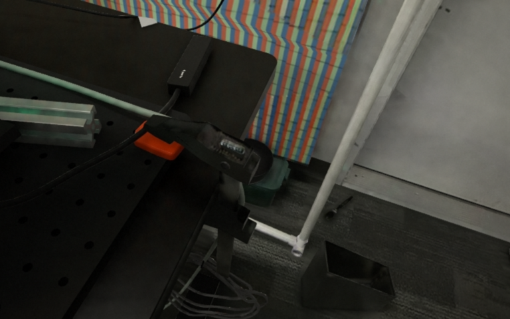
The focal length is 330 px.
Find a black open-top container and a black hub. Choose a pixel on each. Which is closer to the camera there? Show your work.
Black open-top container: at (328, 274), depth ~ 86.1 cm
Black hub: at (194, 50), depth ~ 36.5 cm
Compare the depths: 36.5 < 86.1
Closer: black hub
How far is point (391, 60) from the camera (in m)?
0.65
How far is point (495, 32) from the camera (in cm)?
94.6
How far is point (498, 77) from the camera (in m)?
1.03
